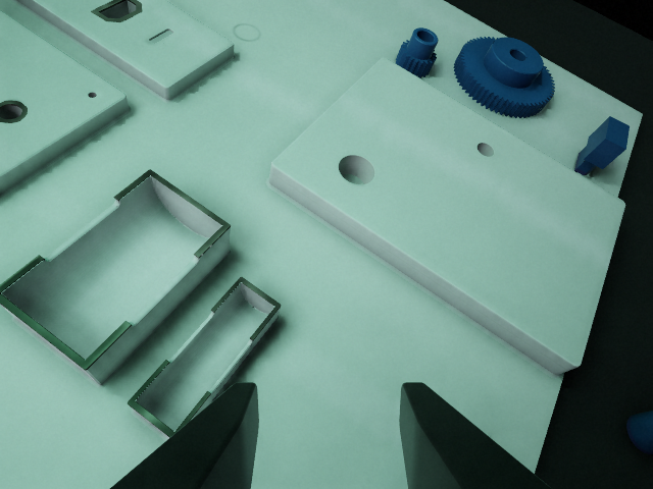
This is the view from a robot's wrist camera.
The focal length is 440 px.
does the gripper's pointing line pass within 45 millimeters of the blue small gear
no
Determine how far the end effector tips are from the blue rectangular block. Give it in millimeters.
Close to 223 millimeters.
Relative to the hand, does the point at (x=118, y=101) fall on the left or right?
Left!
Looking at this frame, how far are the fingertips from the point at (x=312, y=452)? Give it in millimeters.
About 73 millimeters straight-line.
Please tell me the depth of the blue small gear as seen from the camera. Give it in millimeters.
The blue small gear sits about 254 millimeters away.
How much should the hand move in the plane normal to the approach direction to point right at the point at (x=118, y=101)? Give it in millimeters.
Move the gripper 93 millimeters left and 60 millimeters up.
